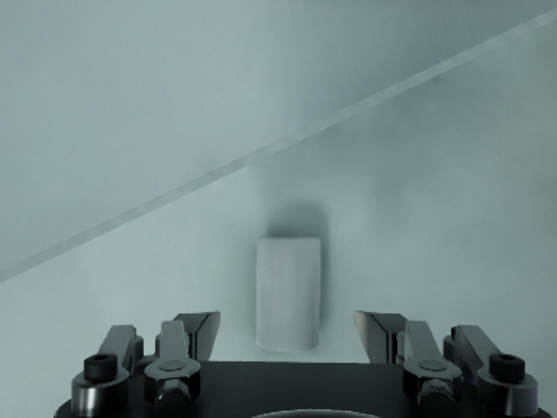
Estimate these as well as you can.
**Question:** Roughly how far is the small white cylinder @ (x=286, y=309) from the point at (x=502, y=185) in the actual scene, in m?
**Answer:** 0.166

**Question:** Roughly how far is the point at (x=295, y=79) from the point at (x=112, y=328) in the actual scene, in m?
**Answer:** 0.099

**Question:** Roughly how far is the point at (x=38, y=209) from the point at (x=411, y=132) in the actual scene, in m?
**Answer:** 0.222

